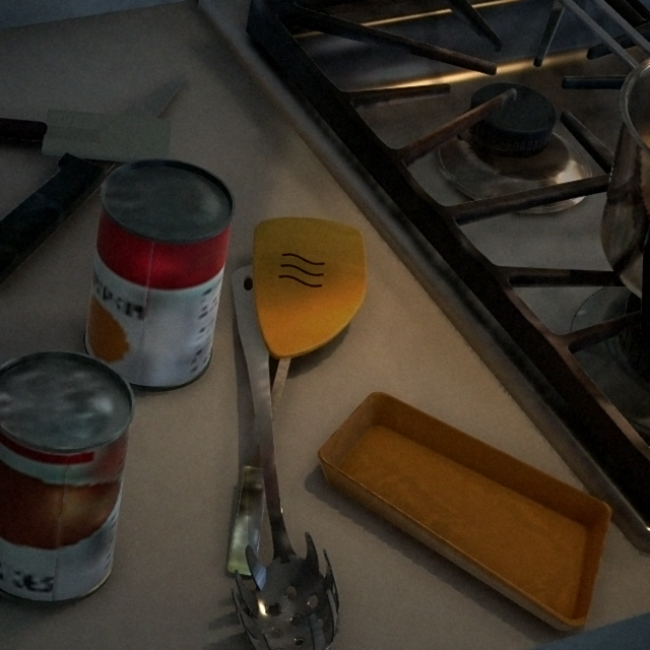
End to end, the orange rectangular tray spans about 0.17 meters.
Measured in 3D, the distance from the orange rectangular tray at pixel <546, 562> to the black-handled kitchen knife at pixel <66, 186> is 0.40 meters.
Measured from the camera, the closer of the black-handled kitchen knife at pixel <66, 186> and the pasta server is the pasta server.
